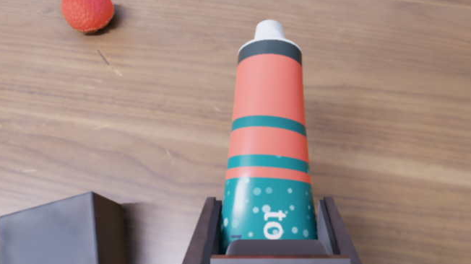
<question>For alignment with the gray block, what lateral step should the arm take (cm)?</question>
<answer>left by 11cm</answer>
<question>Quick one: depth of the gray block (cm)?</question>
<answer>19cm</answer>
